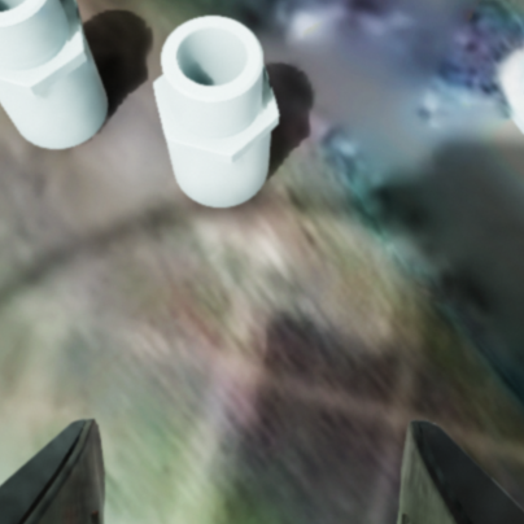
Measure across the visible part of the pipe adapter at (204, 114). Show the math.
Actual size ~ 3.2 cm
Edges: (162, 125), (274, 97)
Size in pixels = sqrt((274 - 162)**2 + (125 - 97)**2) = 115 px
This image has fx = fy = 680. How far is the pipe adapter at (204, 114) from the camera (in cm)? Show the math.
Distance = focal length * actual size / size in pixels = 680 * 3.2 / 115 = 18.9 cm
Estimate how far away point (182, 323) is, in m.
0.205
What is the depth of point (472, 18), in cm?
25.2
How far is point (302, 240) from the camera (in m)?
0.217
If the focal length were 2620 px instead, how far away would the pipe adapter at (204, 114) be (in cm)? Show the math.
Distance = focal length * actual size / size in pixels = 2620 * 3.2 / 115 = 72.9 cm
